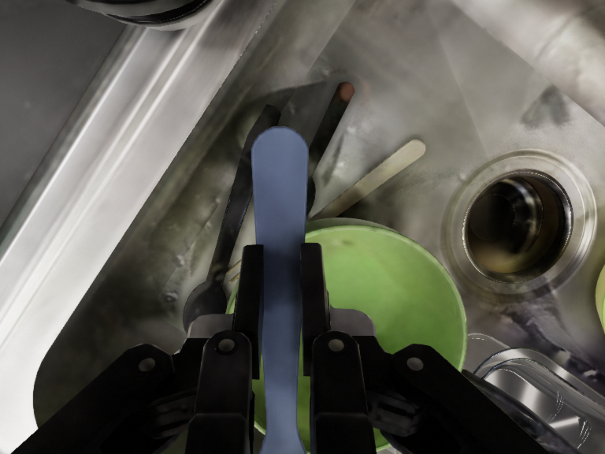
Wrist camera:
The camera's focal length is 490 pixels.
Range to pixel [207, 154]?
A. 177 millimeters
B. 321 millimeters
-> B.
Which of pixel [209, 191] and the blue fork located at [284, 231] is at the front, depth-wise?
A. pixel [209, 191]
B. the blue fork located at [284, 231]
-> B.
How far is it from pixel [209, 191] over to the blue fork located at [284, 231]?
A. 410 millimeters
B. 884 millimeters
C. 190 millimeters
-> C.
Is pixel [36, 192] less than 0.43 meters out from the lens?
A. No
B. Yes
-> B.
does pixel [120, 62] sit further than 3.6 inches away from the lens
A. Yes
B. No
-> A.
